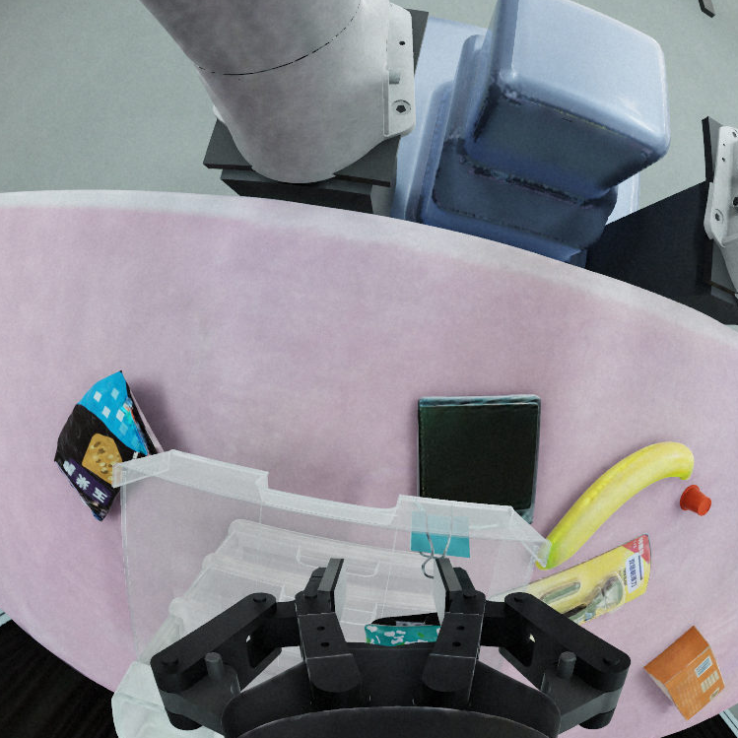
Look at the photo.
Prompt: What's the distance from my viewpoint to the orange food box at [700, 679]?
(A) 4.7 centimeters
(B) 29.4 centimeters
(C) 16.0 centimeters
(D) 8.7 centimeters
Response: (B) 29.4 centimeters

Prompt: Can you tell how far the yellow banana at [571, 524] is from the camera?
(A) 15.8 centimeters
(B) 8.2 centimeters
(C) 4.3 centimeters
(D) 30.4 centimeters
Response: (D) 30.4 centimeters

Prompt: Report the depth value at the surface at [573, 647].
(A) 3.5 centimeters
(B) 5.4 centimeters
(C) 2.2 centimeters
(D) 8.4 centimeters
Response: (D) 8.4 centimeters

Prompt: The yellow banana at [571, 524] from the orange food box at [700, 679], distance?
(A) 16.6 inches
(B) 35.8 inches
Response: (A) 16.6 inches

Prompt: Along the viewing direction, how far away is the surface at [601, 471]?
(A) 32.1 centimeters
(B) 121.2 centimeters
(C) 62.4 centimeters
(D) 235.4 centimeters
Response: (A) 32.1 centimeters

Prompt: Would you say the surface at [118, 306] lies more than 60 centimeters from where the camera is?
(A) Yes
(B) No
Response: (B) No

